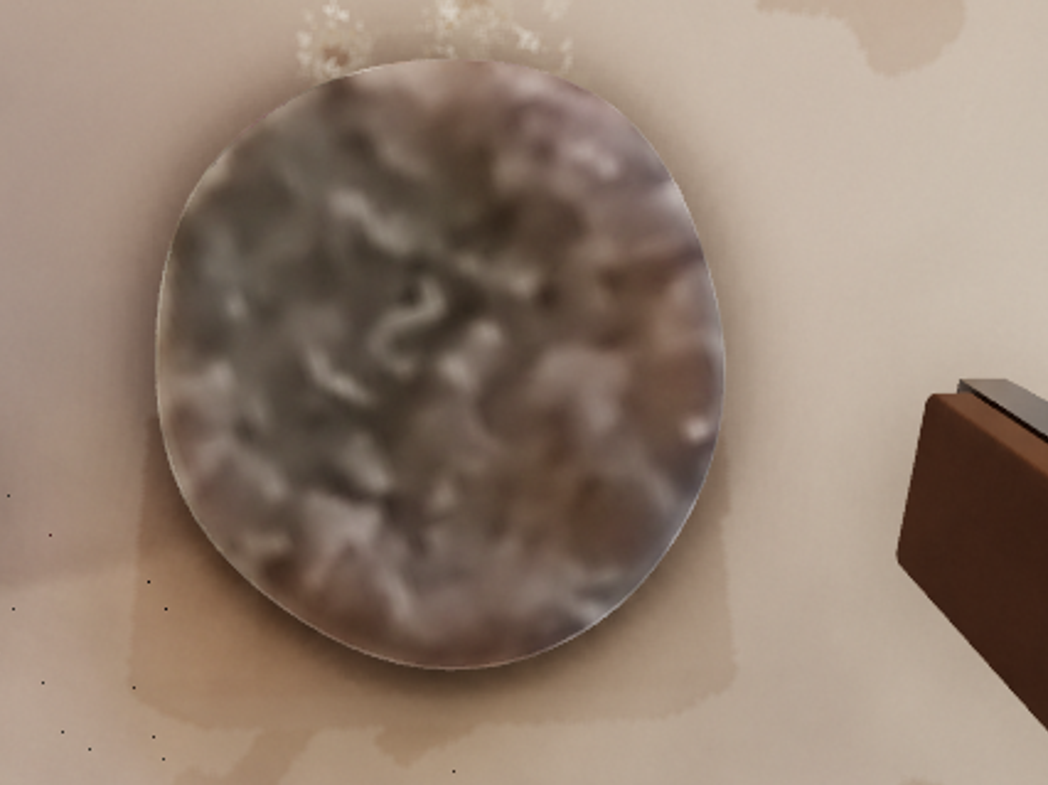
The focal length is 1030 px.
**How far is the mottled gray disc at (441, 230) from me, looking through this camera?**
11.0 centimeters

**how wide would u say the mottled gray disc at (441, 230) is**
6.1 centimeters

